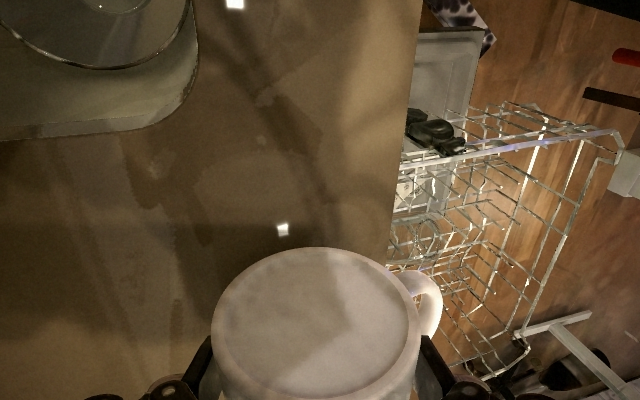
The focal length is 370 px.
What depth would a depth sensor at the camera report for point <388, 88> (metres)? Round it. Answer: 0.17
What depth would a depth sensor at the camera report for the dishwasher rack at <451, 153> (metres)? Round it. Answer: 0.41
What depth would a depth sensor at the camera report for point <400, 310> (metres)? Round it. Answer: 0.15
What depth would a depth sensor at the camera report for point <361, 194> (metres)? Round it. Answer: 0.20
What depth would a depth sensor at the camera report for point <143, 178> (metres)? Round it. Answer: 0.16
